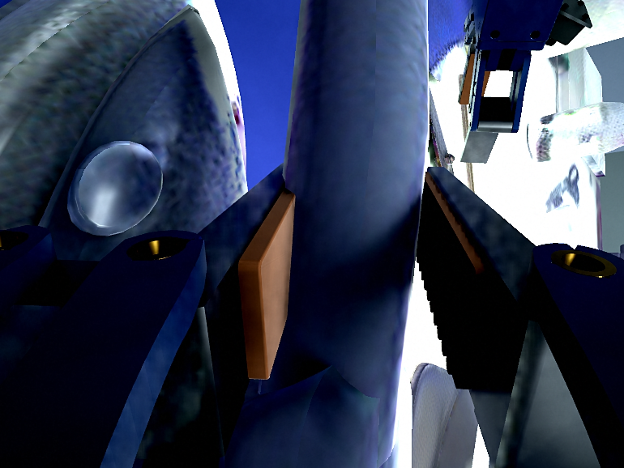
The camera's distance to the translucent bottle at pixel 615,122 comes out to 0.559 meters.
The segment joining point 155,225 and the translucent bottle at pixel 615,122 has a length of 0.695 meters.
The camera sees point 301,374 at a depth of 0.071 meters.
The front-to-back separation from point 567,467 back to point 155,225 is 0.070 meters.
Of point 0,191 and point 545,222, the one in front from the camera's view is point 0,191.
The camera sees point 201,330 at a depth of 0.043 meters.
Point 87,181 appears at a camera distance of 0.096 meters.
